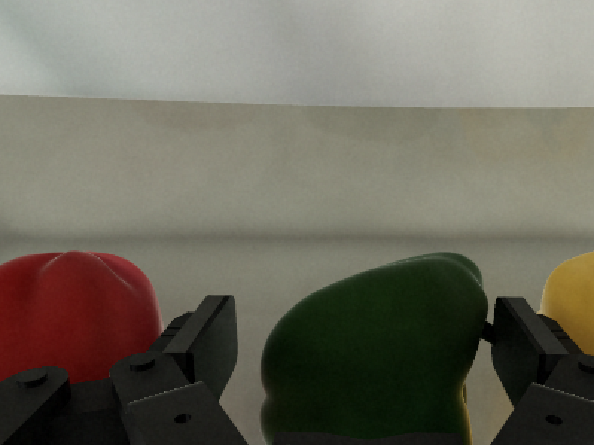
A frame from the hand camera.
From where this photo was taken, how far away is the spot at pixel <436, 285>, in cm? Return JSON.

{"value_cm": 12.8}

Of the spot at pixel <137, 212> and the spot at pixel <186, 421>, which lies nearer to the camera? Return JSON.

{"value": "spot at pixel <186, 421>"}

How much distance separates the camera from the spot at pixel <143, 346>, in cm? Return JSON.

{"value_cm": 14.4}

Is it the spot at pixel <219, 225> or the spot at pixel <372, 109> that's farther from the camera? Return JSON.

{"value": "spot at pixel <219, 225>"}

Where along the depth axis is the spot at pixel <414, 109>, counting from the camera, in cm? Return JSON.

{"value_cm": 17.7}

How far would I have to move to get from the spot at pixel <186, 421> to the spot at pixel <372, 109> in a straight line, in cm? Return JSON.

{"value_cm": 12.8}

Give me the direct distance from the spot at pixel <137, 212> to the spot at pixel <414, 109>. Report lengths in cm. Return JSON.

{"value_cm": 12.2}

